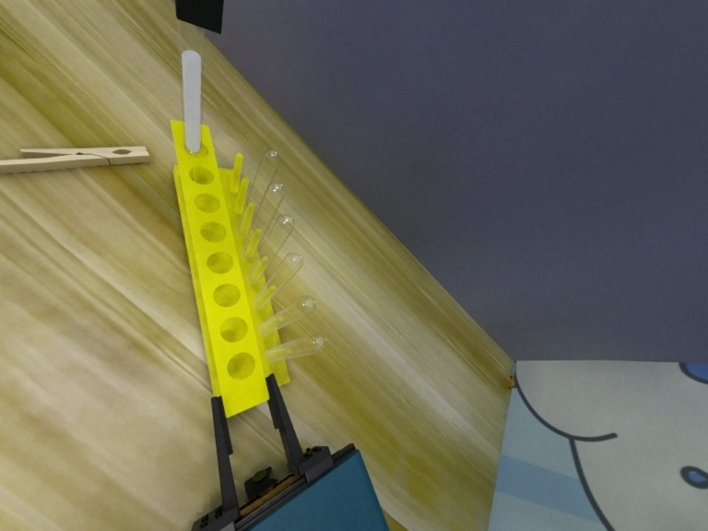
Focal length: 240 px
depth of the empty test tube at pixel (278, 234)
I need it in millimeters. Just the number.
199
For the spot at (115, 19) and the wooden test tube holder at pixel (70, 160), how much farther from the camera is the first in millimeters? Just the number.
93
How much is the distance from the wooden test tube holder at pixel (70, 160) to the empty test tube at pixel (278, 234) in millimeters? Just the number.
265
Camera distance of the spot at (144, 250) in millimeters? Just the number.
276
Which sits closer to the camera, the spot at (369, 215) or the spot at (107, 235), in this frame?
spot at (107, 235)
I want to know how far the spot at (76, 359) is from the camera. I need it in millimeters. Just the number.
223
